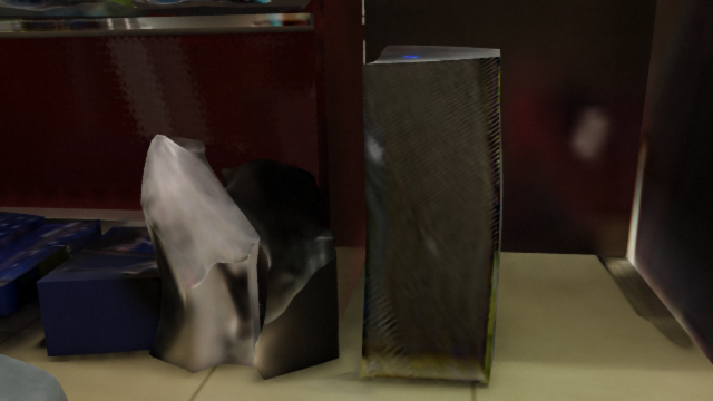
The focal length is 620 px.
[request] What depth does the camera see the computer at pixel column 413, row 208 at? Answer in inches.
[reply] 31.8 inches
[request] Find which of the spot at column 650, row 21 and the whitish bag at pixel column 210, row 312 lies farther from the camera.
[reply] the spot at column 650, row 21
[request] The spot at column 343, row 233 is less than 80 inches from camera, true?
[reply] yes
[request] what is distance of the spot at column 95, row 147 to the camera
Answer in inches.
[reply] 59.1 inches
